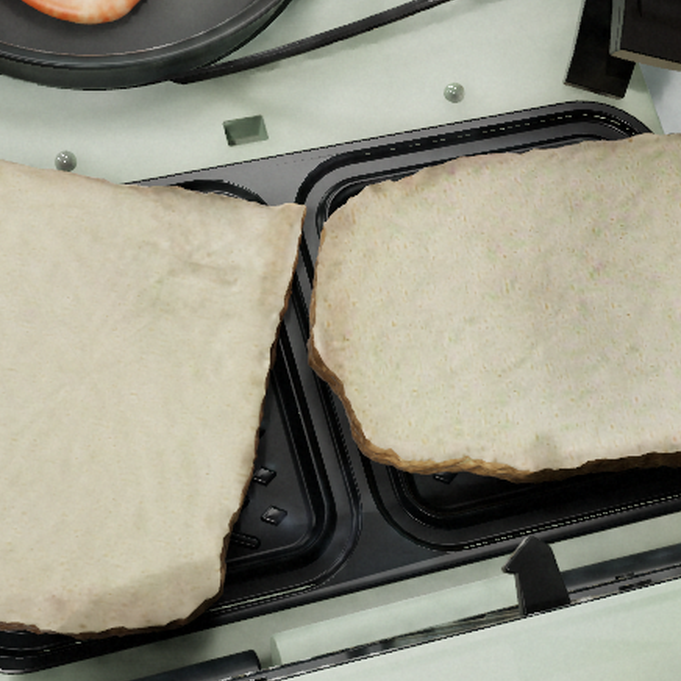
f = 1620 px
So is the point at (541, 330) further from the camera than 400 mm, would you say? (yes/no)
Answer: Yes.
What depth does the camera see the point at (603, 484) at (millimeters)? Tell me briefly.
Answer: Somewhere near 471 mm.
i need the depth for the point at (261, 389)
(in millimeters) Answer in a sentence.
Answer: I'd say 455 mm.
